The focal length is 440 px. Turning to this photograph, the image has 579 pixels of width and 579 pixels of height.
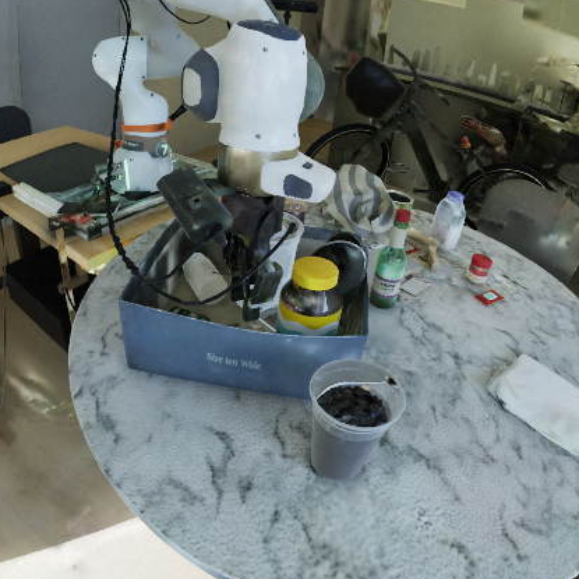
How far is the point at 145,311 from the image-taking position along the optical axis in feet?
1.642

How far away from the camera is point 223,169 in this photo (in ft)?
1.481

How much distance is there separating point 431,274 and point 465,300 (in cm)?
9.9

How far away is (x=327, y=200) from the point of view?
102.5 cm

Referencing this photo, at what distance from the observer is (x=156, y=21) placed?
770 mm

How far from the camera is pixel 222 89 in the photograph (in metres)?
0.416

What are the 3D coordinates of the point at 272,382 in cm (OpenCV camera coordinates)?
(-2.1, 11.7, 54.2)

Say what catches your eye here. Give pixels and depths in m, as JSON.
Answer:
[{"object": "white paper", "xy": [549, 408], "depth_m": 0.566}, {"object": "green bottle", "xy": [380, 290], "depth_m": 0.728}, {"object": "cup", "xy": [343, 466], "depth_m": 0.434}]

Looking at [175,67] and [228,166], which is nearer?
[228,166]

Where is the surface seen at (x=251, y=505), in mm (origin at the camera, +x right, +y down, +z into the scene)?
(-39, 227, 422)

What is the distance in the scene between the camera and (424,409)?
1.844ft

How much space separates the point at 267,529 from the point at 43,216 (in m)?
0.940

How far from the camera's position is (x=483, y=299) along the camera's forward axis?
808 millimetres

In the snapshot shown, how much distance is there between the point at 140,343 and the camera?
53.5 centimetres

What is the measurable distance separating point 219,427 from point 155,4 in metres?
0.794

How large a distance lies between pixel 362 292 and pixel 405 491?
277mm

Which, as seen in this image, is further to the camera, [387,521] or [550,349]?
[550,349]

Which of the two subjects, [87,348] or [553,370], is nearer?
[87,348]
